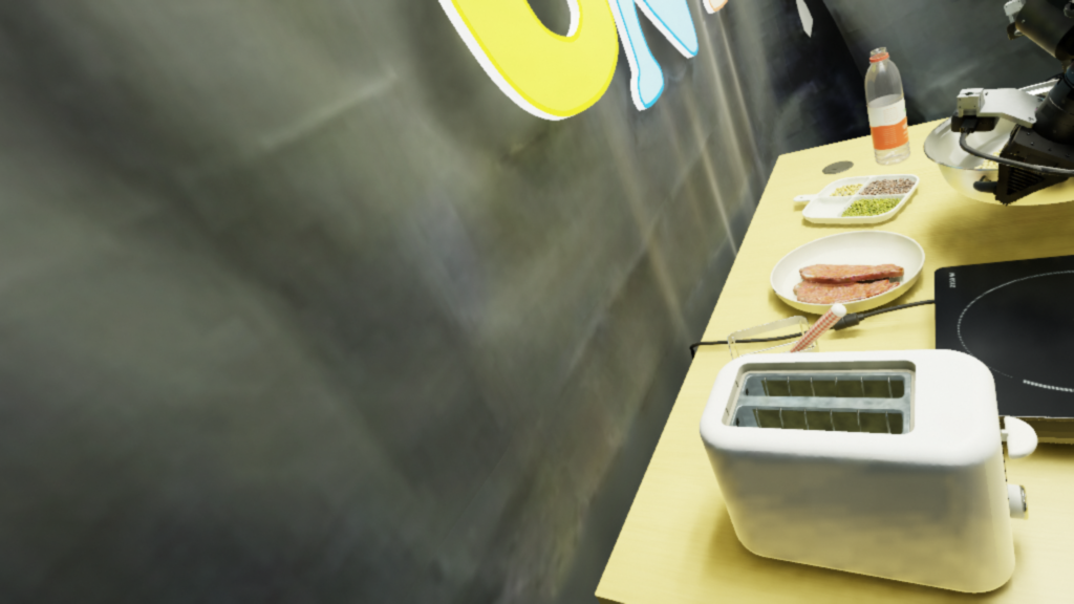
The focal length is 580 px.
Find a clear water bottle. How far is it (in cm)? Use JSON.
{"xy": [890, 112], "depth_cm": 110.9}
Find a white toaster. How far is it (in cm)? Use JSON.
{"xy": [887, 487], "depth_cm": 45.3}
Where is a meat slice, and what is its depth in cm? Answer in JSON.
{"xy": [890, 270], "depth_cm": 85.1}
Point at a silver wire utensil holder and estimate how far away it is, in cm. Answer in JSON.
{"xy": [780, 324], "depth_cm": 72.8}
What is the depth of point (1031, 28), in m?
0.602
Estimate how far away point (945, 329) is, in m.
0.671
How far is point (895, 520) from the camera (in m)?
0.469
